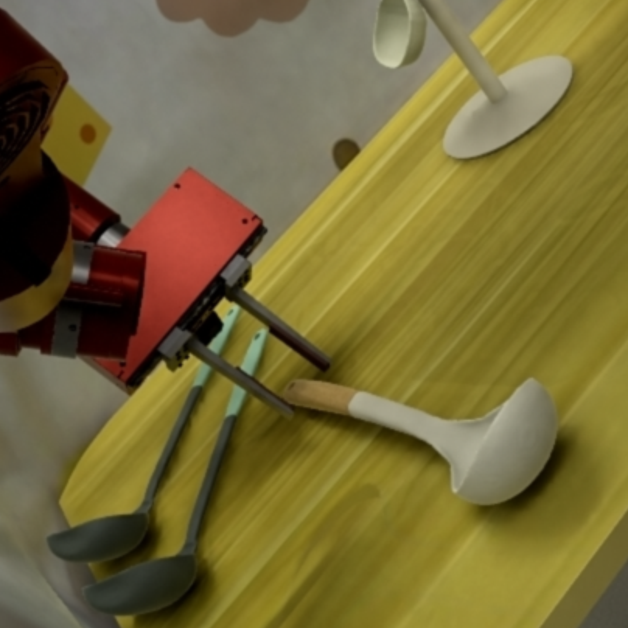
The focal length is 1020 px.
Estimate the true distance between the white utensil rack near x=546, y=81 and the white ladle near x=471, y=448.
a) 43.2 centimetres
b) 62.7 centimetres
a)
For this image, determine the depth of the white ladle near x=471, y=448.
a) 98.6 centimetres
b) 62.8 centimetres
b)
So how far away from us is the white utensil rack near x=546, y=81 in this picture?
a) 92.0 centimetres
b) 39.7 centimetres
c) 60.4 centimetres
a)
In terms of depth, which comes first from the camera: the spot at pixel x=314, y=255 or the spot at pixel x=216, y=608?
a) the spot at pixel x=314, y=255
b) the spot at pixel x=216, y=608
b)
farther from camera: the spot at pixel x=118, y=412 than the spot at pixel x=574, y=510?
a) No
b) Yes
b)
